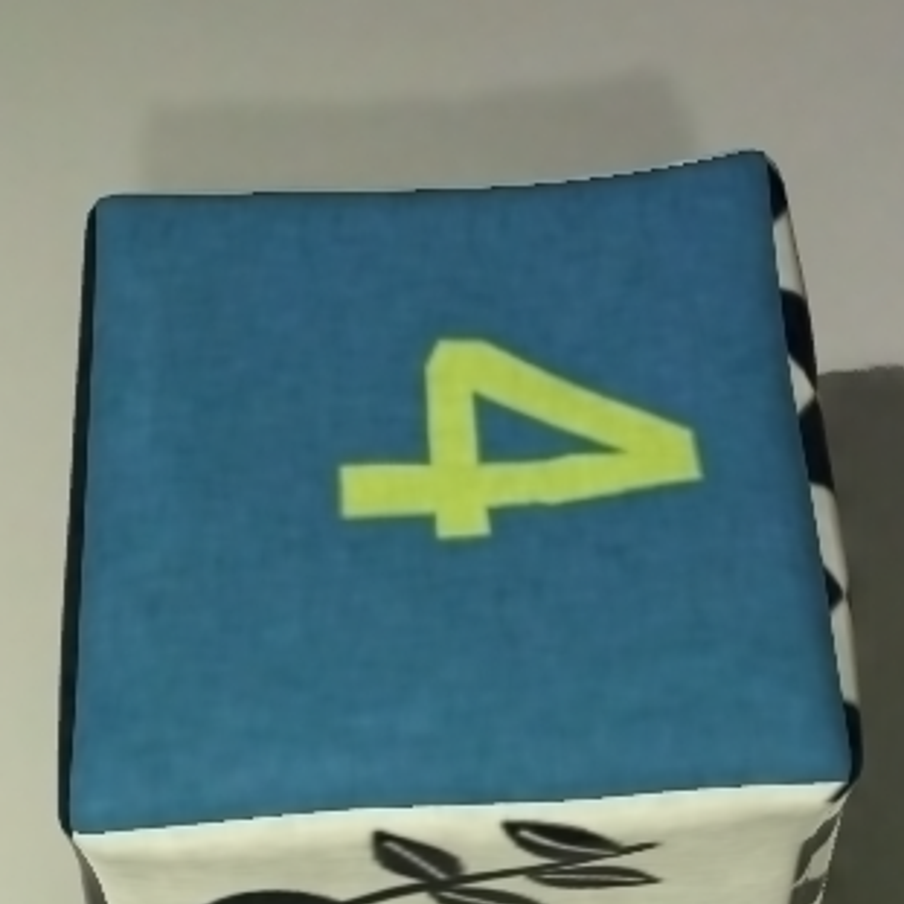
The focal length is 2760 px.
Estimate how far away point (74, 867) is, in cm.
35.4
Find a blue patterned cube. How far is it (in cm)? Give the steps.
Position in the image: (443, 655)
Endpoints: (58, 737), (856, 681)
Size in pixels = sqrt((856 - 58)^2 + (737 - 681)^2) = 800 px
Actual size ≈ 8.0 cm
Depth = focal length * actual size / size in pixels = 2760 * 8.0 / 800 = 27.6 cm
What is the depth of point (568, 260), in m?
0.30
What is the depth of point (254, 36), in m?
0.42
